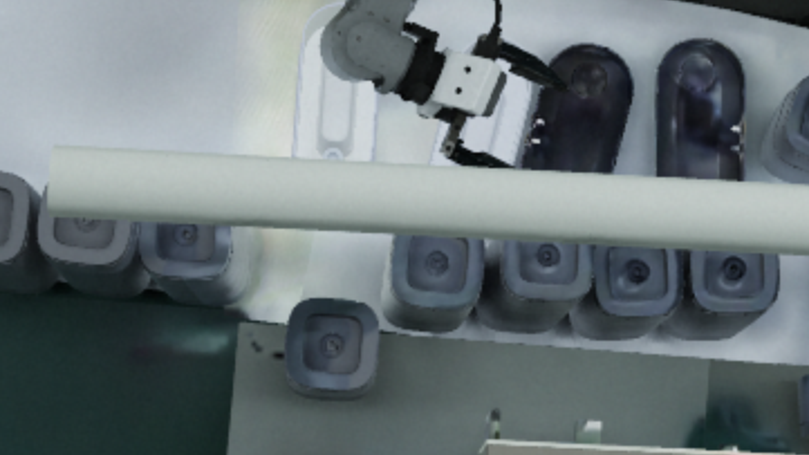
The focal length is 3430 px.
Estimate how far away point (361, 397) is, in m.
2.97
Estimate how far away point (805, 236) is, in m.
2.09
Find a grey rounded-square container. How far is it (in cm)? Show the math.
Pixel: (350, 353)
Edge pixels: (331, 298), (331, 396)
Size in the image = 396 − 298 = 98 px
Actual size ≈ 8.2 cm
Distance from the camera = focal length × actual size ÷ size in the image = 3430 × 8.2 ÷ 98 = 287.0 cm
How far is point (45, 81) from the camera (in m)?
3.11
